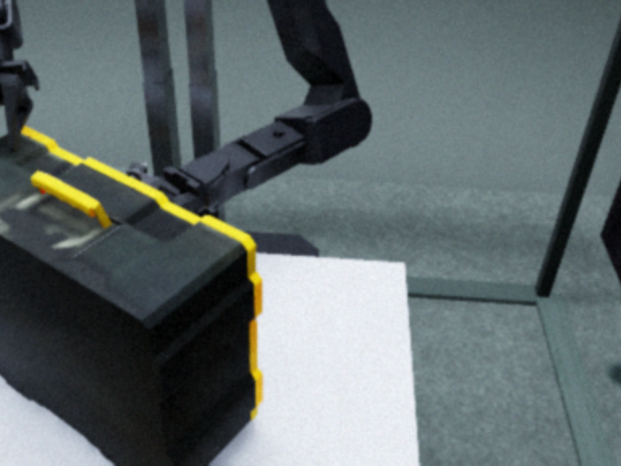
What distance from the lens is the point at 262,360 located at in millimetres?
1038

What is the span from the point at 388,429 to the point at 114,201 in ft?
1.533

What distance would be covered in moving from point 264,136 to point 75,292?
1.840 feet

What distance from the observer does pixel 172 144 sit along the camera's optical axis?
1538 millimetres

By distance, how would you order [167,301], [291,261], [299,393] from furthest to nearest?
1. [291,261]
2. [299,393]
3. [167,301]

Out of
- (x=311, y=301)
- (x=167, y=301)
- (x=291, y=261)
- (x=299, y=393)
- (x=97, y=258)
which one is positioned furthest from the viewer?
(x=291, y=261)

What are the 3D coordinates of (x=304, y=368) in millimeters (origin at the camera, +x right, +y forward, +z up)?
(-8, 1029, -195)

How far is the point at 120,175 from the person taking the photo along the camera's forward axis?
838 mm

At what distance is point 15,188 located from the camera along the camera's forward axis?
0.811 m

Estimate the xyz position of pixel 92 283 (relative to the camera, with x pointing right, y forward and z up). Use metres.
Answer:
(-0.212, 0.691, -0.050)

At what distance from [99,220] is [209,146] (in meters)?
0.782

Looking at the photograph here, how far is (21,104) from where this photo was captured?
879 mm

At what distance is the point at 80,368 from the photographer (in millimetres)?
800

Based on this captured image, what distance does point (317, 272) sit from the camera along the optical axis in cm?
119.4

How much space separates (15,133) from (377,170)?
2081 millimetres

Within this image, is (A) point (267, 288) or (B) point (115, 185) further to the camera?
(A) point (267, 288)

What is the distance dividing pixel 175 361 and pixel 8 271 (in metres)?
0.232

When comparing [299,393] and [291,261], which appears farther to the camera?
[291,261]

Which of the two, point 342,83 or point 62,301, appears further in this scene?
point 342,83

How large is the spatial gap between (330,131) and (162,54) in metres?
0.413

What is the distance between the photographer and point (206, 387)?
31.19 inches

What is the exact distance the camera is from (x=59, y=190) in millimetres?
764

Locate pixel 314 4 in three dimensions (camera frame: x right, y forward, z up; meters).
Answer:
(0.007, 1.202, 0.386)
